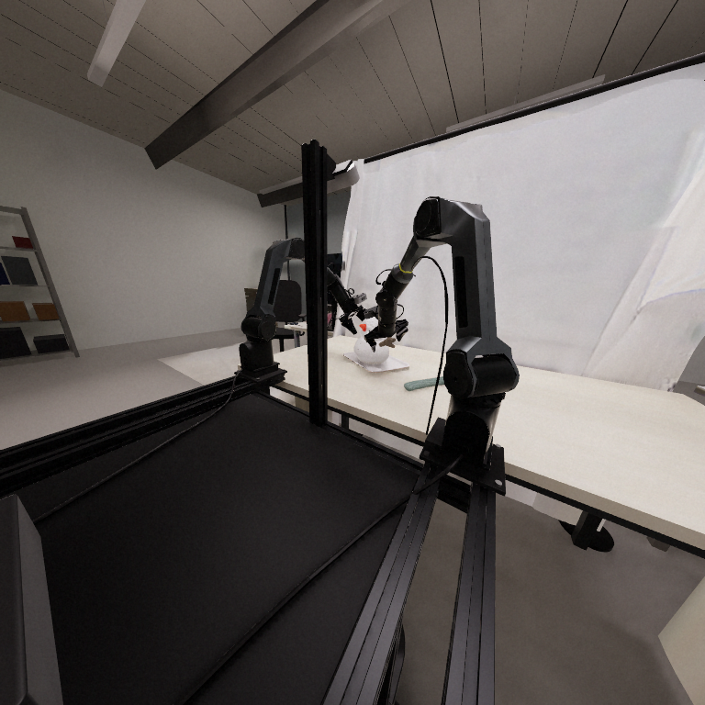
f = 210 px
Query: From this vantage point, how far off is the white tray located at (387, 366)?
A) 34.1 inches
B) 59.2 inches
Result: A
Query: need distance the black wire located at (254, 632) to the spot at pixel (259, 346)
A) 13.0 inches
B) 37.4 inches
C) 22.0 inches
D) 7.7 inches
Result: C
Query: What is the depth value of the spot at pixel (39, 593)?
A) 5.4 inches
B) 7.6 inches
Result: B
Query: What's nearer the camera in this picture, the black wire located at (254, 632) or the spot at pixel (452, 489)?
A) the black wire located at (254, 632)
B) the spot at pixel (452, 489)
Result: A
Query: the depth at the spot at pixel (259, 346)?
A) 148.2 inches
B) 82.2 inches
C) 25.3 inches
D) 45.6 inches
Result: C
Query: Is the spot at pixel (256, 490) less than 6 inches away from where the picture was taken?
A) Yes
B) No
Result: B
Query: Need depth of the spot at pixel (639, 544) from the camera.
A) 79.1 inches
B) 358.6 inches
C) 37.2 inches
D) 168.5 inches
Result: C
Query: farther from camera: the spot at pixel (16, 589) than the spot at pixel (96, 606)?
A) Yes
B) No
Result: B
